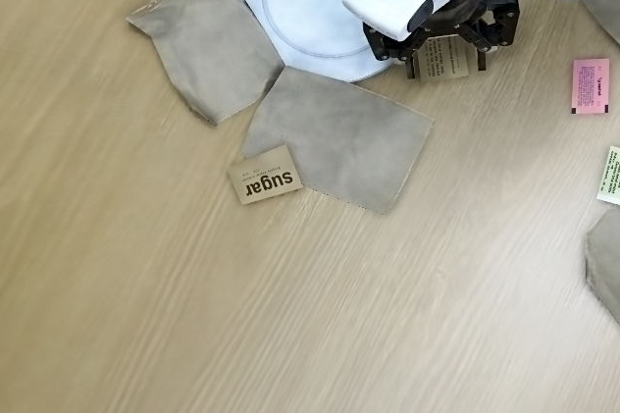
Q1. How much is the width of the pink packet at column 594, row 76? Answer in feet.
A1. 0.1 ft

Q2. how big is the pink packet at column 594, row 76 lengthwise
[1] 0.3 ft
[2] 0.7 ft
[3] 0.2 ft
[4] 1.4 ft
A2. [3] 0.2 ft

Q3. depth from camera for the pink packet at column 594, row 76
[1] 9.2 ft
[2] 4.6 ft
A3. [2] 4.6 ft

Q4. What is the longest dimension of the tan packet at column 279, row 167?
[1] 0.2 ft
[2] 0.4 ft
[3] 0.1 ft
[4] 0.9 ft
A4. [1] 0.2 ft

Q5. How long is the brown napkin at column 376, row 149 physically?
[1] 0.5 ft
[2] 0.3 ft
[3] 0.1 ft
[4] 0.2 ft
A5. [1] 0.5 ft

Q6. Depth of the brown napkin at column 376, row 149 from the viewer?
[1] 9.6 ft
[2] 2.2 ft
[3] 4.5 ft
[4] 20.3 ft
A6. [3] 4.5 ft

